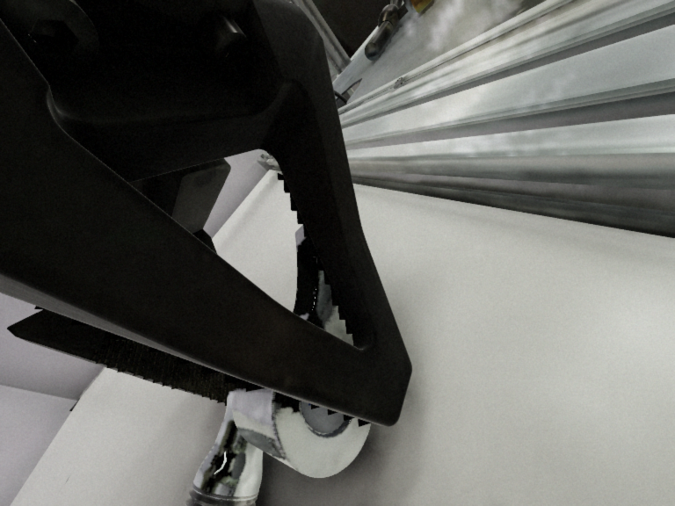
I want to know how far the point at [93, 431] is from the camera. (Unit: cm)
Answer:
27.4
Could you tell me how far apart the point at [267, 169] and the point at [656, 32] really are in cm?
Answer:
60.9
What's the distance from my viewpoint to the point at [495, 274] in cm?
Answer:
6.3
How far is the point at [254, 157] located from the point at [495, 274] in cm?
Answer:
60.9
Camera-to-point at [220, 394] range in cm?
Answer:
9.4
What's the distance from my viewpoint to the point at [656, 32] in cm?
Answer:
5.7
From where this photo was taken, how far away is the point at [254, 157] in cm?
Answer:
56.9
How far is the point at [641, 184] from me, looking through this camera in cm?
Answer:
4.9
